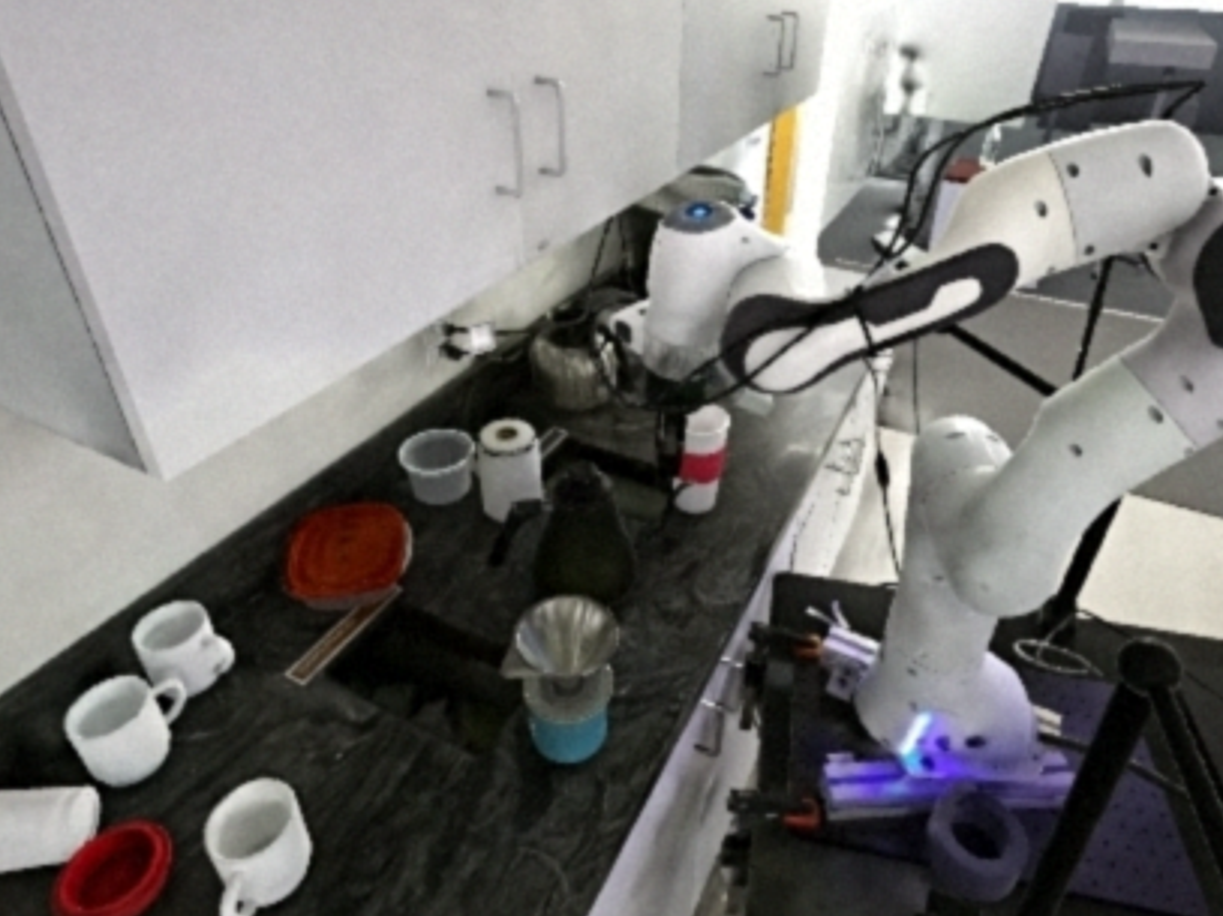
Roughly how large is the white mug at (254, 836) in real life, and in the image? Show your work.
True size: about 10.9 cm
Endpoints: (243, 784), (270, 903)
Size in the image = sqrt((270 - 243)^2 + (903 - 784)^2) = 122 px
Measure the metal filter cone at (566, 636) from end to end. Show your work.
True size: about 10.9 cm
Endpoints: (514, 636), (618, 636)
Size in the image = 618 - 514 = 104 px
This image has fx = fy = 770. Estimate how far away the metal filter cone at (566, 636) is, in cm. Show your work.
Distance = focal length * true size / size in the image = 770 * 10.9 / 104 = 80.7 cm
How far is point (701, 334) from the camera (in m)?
0.78
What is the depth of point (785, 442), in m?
1.40
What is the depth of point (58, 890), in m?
0.71
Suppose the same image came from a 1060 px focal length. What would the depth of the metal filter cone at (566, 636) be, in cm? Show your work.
Distance = focal length * true size / size in the image = 1060 * 10.9 / 104 = 111.1 cm
